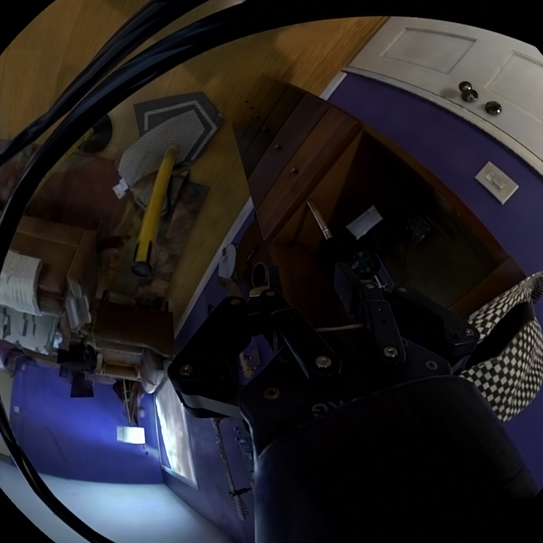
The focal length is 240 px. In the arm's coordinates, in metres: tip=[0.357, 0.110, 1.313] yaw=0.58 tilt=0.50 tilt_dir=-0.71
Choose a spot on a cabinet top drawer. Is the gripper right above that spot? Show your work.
Cabinet top drawer: at (291, 180)
Where the gripper would land: (223, 78)
Error right in the image ≈ 0.099 m
Error up in the image ≈ -0.153 m
Image right, in the arm's axes = (cos(yaw), sin(yaw)) = (cos(0.58), sin(0.58)) = (0.836, 0.548)
Image up, in the arm's axes = (-sin(yaw), cos(yaw)) = (-0.548, 0.836)
Move = error right × image right + error up × image up = 0.099 × (0.836, 0.548) + (-0.153) × (-0.548, 0.836) = (0.167, -0.074) m
New position = tip + move = (0.357, 0.110) + (0.167, -0.074) = (0.524, 0.036) m
Length of the move = √(0.167² + (-0.074)²) = 0.183 m
Lined up (within 0.02 m)? 0.183 ≥ 0.02, so no
